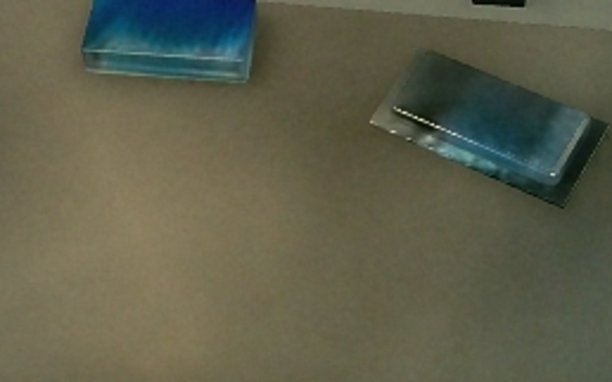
Range to the dark rectangular block at <511, 119>?
(A) 822 millimeters
(B) 531 millimeters
Answer: (A) 822 millimeters
Range to pixel <126, 309>?
(A) 789 millimeters
(B) 365 millimeters
Answer: (A) 789 millimeters
Range to pixel <8, 224>?
(A) 419 millimeters
(B) 586 millimeters
(C) 821 millimeters
(D) 1149 millimeters
Answer: (C) 821 millimeters
Range to pixel <579, 36>?
(A) 870 millimeters
(B) 359 millimeters
(C) 559 millimeters
(D) 1353 millimeters
Answer: (A) 870 millimeters
Range to pixel <563, 309>?
(A) 1624 millimeters
(B) 778 millimeters
(C) 7077 millimeters
(D) 3390 millimeters
Answer: (B) 778 millimeters
Range to pixel <589, 162>?
(A) 1347 millimeters
(B) 821 millimeters
Answer: (B) 821 millimeters
In this image, is pixel <243, 226> over 1000 millimeters away from the camera?
(A) No
(B) Yes
Answer: (A) No
I'd like to know the distance between pixel <8, 224> and the dark rectangular block at <511, 119>.
(A) 279 millimeters
(B) 399 millimeters
Answer: (A) 279 millimeters
